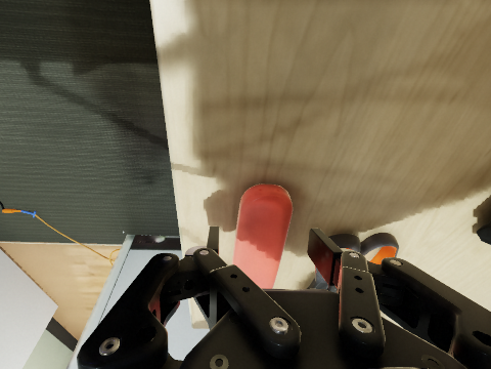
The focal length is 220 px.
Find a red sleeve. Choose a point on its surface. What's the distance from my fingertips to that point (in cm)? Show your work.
Where the fingertips would meet: at (263, 237), depth ≈ 16.8 cm
Red sleeve: at (266, 223), depth ≈ 15.6 cm
Forward = object depth − fingertip depth = 15.6 − 16.8 = -1.2 cm
Right of the fingertips ≈ 0.1 cm
Down from the fingertips ≈ -1.2 cm
Distance = √(forward² + right² + down²) = √((-1.2)² + 0.1² + (-1.2)²) = 1.7 cm
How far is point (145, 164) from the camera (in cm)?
104.2
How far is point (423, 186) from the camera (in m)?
0.16
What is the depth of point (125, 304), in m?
0.08
